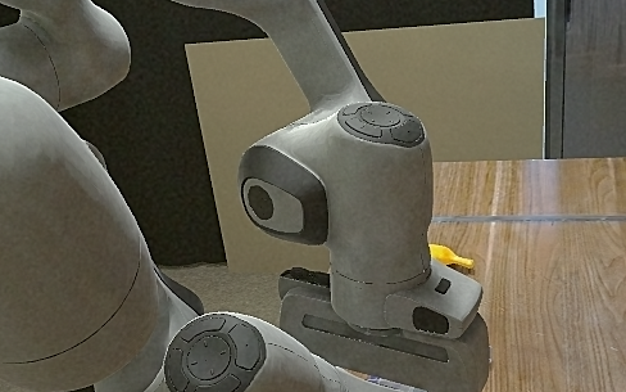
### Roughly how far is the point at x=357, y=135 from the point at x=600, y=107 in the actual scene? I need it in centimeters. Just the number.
211

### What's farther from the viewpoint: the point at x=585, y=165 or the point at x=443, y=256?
point at x=585, y=165

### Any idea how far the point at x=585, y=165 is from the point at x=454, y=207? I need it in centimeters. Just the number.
25

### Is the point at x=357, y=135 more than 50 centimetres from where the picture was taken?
yep

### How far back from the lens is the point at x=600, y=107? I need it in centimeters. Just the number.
258

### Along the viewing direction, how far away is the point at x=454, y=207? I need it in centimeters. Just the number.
130

